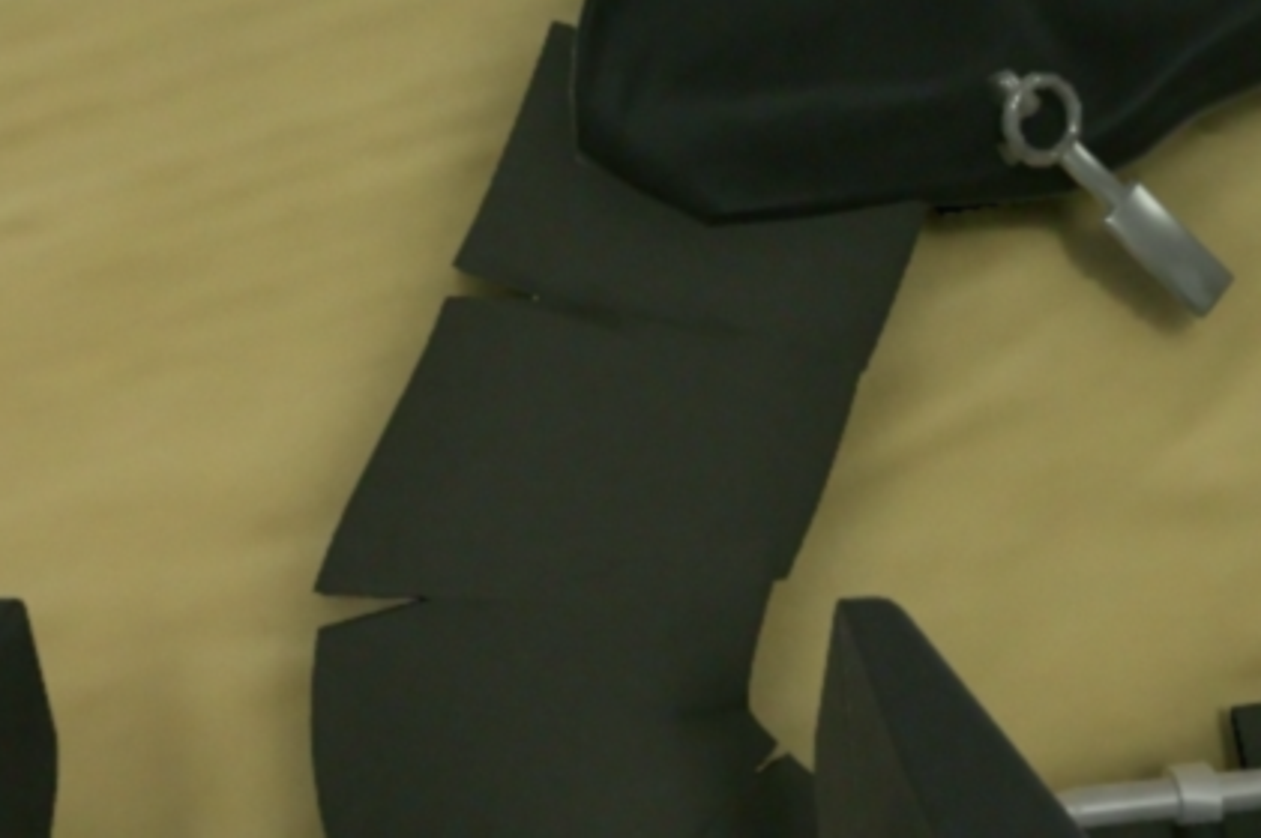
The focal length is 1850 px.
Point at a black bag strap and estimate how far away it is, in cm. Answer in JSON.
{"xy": [567, 573], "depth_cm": 15.9}
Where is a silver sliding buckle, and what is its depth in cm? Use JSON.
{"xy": [1253, 791], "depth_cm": 15.1}
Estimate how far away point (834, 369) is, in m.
0.16
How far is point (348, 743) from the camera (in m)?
0.16
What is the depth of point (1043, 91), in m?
0.16
